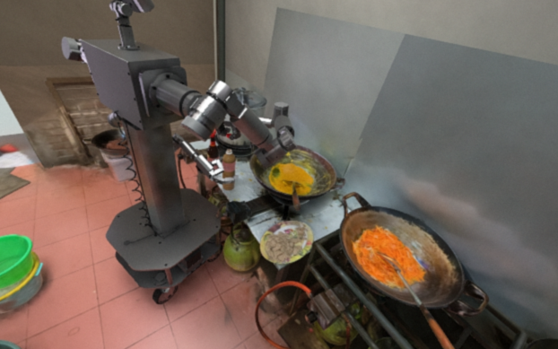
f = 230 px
1. What's the distance to the wok at (449, 275) from the camera position?
Depth: 0.866 m.
2. Between the spot at pixel (393, 98) and the spot at pixel (226, 258), which is nearer the lens?
That's the spot at pixel (393, 98).
3. If I'm looking through this camera, how far away is the spot at pixel (466, 45)?
I'd say 0.876 m.
4. distance camera the spot at pixel (461, 199)
It's about 0.945 m away.
5. Please determine how far apart the wok at (449, 275) and the spot at pixel (499, 83) are.
They're about 0.698 m apart.
